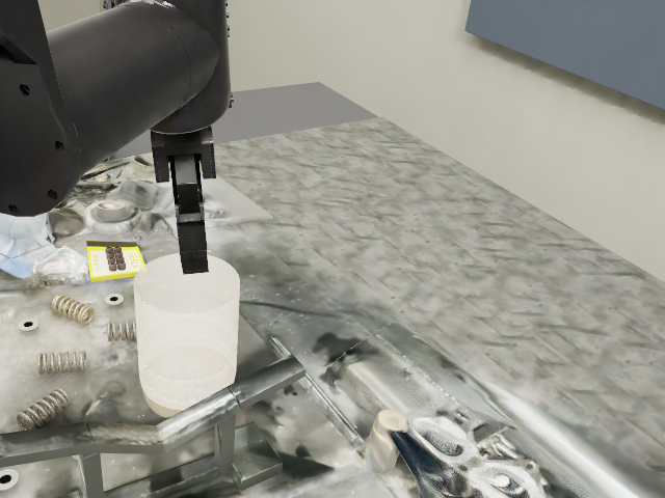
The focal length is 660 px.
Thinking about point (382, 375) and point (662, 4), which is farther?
point (662, 4)

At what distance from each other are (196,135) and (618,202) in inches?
45.61

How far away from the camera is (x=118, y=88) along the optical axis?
0.359 m

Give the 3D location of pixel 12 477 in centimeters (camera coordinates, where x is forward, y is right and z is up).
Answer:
(66.5, -32.1, -23.0)

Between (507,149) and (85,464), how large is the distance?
1.358 metres

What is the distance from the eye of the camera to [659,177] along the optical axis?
137.5 centimetres

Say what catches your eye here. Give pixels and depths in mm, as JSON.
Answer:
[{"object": "long dark grey bar", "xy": [249, 443], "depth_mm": 723}, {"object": "brownish cylindrical punch", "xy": [378, 455], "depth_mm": 717}, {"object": "valve spring", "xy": [41, 356], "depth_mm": 789}, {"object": "clear packet", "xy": [59, 267], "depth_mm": 952}]

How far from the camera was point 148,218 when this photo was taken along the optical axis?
1071mm

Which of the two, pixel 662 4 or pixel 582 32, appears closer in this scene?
pixel 662 4

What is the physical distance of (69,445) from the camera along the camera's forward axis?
565mm

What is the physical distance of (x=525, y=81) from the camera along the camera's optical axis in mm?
1594

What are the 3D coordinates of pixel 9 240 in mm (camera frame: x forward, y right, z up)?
(951, -463, 13)

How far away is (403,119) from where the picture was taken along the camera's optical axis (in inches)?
78.23

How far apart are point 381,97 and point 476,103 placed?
392 mm

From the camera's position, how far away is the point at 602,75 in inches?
54.47

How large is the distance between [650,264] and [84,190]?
1169 millimetres

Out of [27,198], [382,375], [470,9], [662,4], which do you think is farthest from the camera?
[470,9]

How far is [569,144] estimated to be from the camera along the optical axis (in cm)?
153.3
